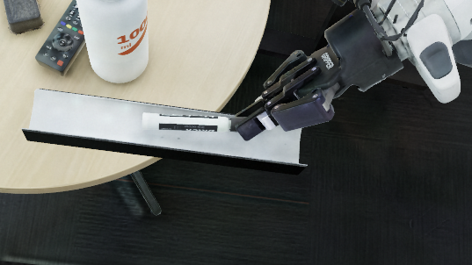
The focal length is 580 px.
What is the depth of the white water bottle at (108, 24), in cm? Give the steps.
Physical size: about 8.6 cm
Edges: (82, 27), (147, 22)
Size in the image = sqrt((147 - 82)^2 + (27 - 22)^2) = 65 px
Distance = focal length * physical size / size in the image = 580 * 8.6 / 65 = 76.7 cm
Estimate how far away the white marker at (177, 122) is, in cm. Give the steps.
Physical size: about 9.5 cm
Edges: (142, 121), (231, 124)
Size in the image = sqrt((231 - 142)^2 + (124 - 121)^2) = 89 px
Distance = focal length * physical size / size in the image = 580 * 9.5 / 89 = 61.9 cm
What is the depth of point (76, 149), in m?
0.864
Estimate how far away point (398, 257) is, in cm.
153.6
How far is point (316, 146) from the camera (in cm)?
161.0
